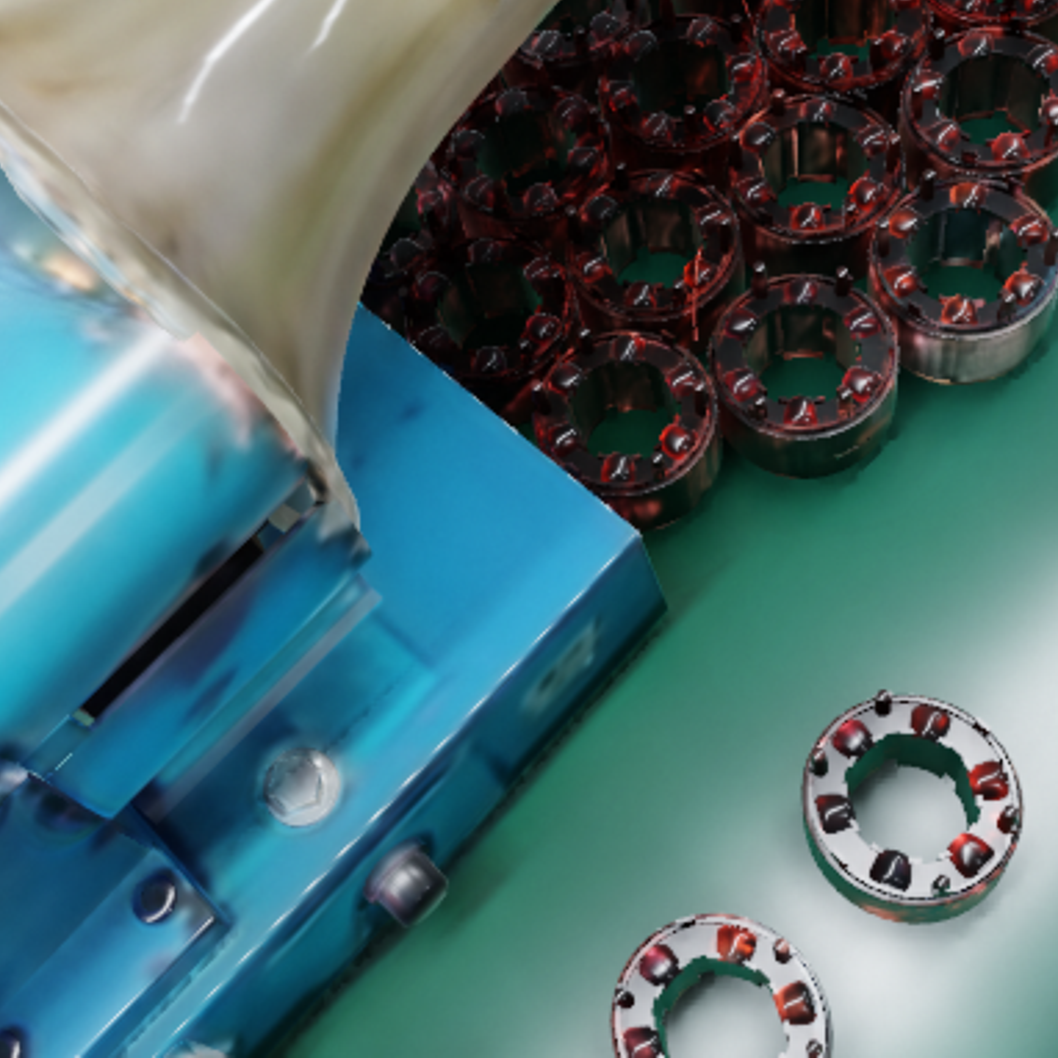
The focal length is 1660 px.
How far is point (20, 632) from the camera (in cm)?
28.3
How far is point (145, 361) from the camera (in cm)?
28.8
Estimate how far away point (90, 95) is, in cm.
30.5
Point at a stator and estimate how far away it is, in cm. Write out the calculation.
Pixel: (940, 884)
Opposite edges: (867, 913), (951, 703)
Size in the image = √((951 - 867)² + (913 - 703)²) = 226 px
Real size ≈ 5.3 cm
Depth = focal length × real size / size in the image = 1660 × 5.3 / 226 = 38.9 cm
